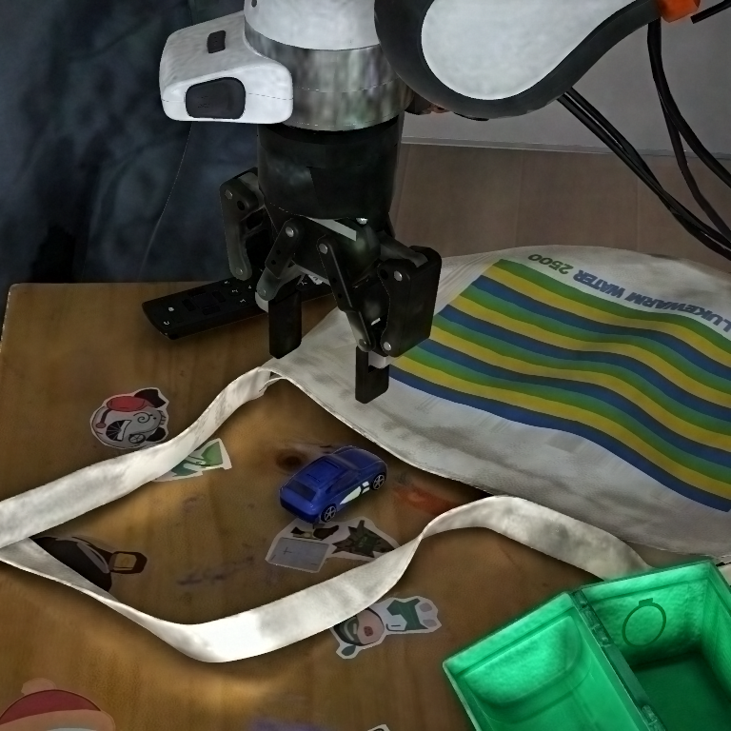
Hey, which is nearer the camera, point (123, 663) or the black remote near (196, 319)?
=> point (123, 663)
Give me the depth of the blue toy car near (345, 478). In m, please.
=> 1.30 meters
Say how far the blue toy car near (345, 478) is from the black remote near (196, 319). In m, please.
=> 0.20 meters
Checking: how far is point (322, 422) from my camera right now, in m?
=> 1.38 meters
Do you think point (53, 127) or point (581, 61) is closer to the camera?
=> point (581, 61)
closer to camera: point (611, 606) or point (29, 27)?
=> point (611, 606)
